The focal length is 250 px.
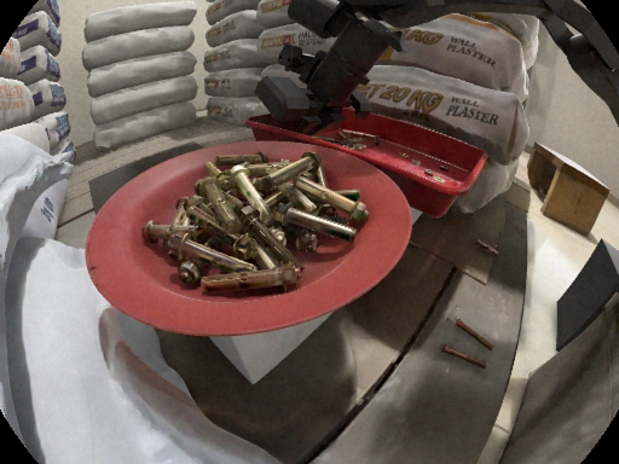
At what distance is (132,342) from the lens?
5.36 inches

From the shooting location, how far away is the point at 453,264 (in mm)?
305

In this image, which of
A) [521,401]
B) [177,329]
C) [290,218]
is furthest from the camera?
[521,401]

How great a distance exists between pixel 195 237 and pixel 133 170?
0.614 metres

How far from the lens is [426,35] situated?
0.937 ft

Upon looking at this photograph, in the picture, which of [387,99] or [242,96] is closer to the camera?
[387,99]

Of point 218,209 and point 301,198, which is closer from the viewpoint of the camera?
point 218,209

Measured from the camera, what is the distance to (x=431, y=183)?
178mm

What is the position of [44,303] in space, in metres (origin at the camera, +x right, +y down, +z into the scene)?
(-0.188, 0.051, 0.095)

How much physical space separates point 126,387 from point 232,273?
100mm

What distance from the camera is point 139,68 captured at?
0.656 meters

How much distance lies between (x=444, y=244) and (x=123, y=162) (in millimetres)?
904

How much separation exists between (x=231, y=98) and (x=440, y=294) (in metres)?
1.003

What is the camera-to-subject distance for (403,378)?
18.4 cm

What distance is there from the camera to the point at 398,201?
0.155 metres

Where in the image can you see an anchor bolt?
(243,179)

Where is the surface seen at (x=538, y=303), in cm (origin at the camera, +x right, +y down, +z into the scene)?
(45.8, 14.4, 32.5)

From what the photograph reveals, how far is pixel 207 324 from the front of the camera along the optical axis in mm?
77

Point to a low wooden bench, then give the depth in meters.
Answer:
(582,191), 0.492 meters
